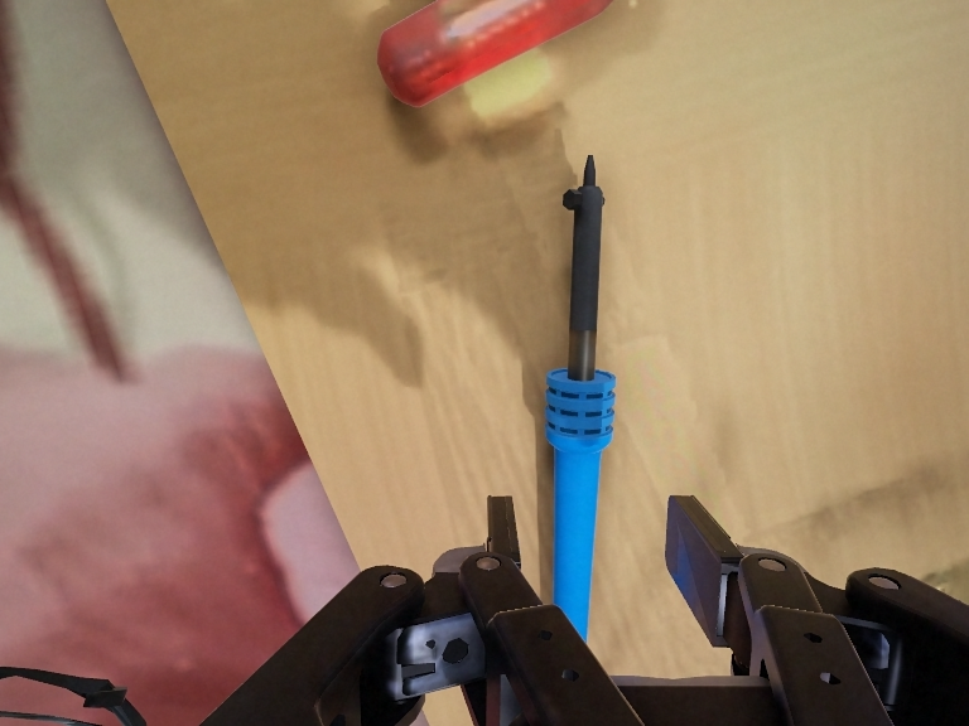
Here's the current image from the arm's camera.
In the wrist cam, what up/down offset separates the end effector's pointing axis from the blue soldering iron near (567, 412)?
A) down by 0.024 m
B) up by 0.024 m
B
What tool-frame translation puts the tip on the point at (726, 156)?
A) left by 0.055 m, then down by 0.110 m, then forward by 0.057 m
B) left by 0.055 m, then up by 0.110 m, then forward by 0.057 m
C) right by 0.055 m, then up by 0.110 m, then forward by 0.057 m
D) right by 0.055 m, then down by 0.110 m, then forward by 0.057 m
C
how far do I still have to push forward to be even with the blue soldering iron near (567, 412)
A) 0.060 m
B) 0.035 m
B
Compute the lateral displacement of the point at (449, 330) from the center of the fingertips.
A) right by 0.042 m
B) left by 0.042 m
B
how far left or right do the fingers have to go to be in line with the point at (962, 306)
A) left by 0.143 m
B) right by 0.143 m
B
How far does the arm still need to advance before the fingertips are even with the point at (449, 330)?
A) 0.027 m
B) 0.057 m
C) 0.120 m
B
